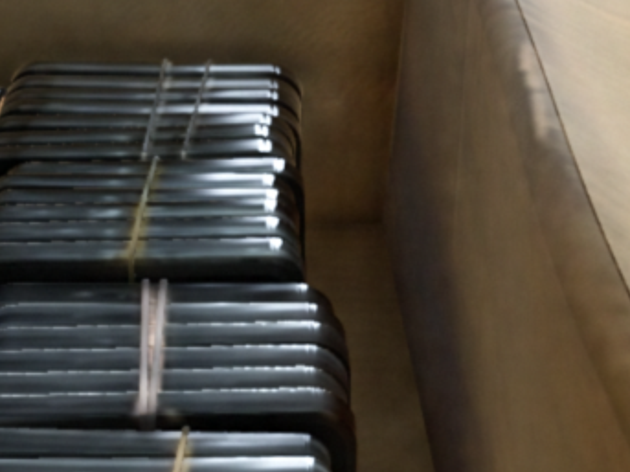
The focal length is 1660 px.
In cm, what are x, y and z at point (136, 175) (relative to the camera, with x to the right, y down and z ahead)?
(-4.4, -1.5, 41.2)

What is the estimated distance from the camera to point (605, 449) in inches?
8.11

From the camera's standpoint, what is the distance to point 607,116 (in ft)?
0.942

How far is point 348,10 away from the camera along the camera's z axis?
47.6 cm

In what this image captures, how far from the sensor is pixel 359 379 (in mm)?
435

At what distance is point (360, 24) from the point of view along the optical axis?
1.569 ft

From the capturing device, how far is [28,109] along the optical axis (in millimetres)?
448

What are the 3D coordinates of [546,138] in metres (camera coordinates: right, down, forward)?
(0.036, -0.015, 0.260)

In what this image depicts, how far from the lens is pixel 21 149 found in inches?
16.89

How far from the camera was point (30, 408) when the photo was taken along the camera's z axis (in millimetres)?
329

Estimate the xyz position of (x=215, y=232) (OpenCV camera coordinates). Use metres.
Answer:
(-0.023, -0.001, 0.383)

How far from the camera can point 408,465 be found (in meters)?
0.402
